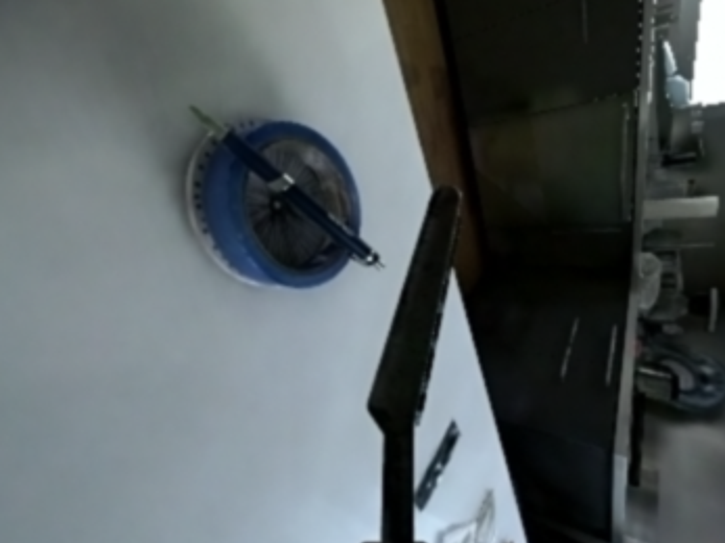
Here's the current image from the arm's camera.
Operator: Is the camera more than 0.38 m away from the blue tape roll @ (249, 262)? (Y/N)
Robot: N
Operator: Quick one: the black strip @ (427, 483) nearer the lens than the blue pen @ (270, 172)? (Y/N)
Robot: N
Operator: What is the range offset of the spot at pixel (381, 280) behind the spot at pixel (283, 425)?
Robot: 0.074 m farther.
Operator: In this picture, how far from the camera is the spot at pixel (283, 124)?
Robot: Close to 0.198 m.
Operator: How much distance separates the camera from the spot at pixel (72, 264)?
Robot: Close to 0.163 m.
